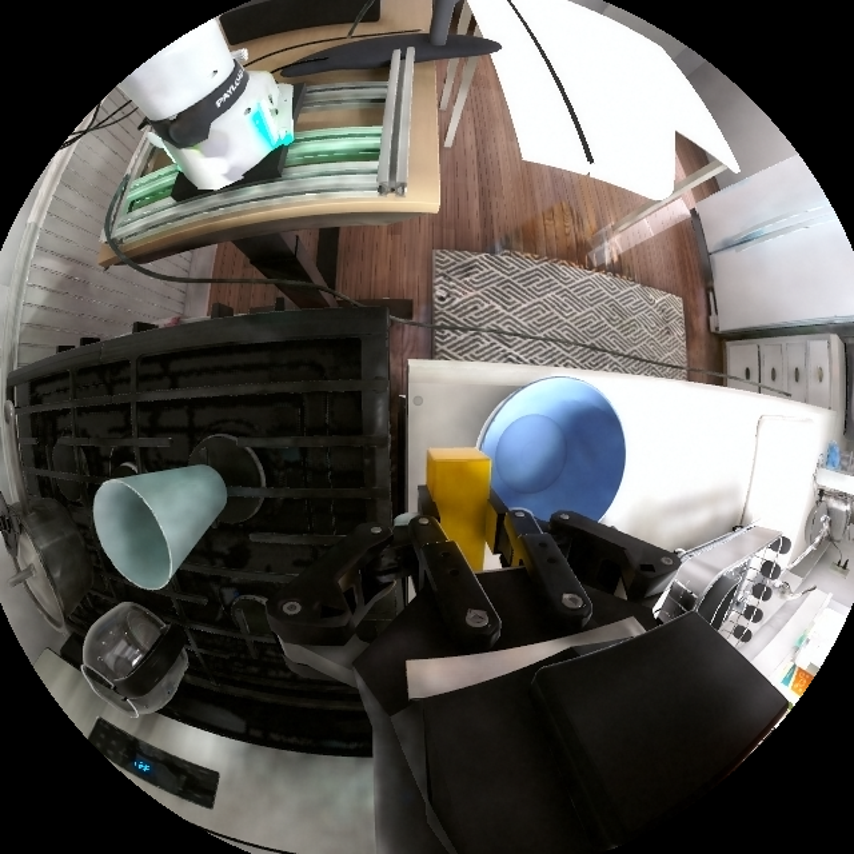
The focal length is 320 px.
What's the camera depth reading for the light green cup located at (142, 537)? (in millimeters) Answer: 189 mm
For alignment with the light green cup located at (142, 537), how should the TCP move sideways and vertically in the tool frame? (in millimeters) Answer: 264 mm to the left, 61 mm down
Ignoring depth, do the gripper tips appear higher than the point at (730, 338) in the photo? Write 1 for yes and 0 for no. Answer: 0
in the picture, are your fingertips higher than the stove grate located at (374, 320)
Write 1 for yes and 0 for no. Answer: 0
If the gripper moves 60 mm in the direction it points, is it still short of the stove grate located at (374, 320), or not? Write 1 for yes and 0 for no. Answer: 1
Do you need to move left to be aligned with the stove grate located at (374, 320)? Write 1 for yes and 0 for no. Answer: 1
